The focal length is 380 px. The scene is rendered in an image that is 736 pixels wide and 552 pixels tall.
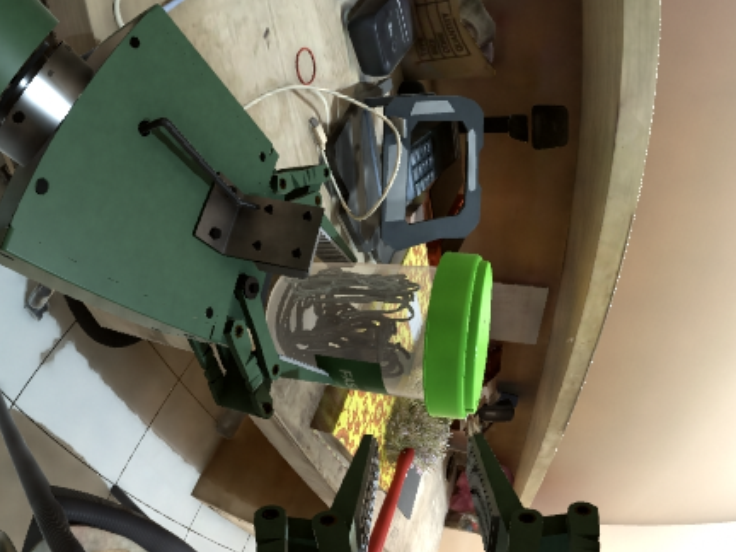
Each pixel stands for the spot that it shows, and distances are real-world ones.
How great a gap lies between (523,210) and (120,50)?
2.440 ft

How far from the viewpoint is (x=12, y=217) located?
67 mm

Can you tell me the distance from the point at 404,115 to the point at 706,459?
1656 mm

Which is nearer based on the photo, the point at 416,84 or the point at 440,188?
the point at 416,84

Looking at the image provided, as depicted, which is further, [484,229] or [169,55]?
[484,229]

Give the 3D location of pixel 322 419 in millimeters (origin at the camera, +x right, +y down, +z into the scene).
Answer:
(-43, 130, 330)

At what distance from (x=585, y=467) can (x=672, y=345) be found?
758mm

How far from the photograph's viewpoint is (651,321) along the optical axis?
739 mm

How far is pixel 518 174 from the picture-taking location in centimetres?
67.8

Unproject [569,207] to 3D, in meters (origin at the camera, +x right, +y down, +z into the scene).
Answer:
(0.393, -0.143, 0.673)

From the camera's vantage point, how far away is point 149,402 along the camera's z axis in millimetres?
998

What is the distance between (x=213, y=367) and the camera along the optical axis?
0.182 m

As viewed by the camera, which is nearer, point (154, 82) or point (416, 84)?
point (154, 82)

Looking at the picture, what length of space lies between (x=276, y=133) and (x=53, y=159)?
0.655ft

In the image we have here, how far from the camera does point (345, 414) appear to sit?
336 millimetres

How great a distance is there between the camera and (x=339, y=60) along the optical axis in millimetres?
330

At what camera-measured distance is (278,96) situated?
0.256 m
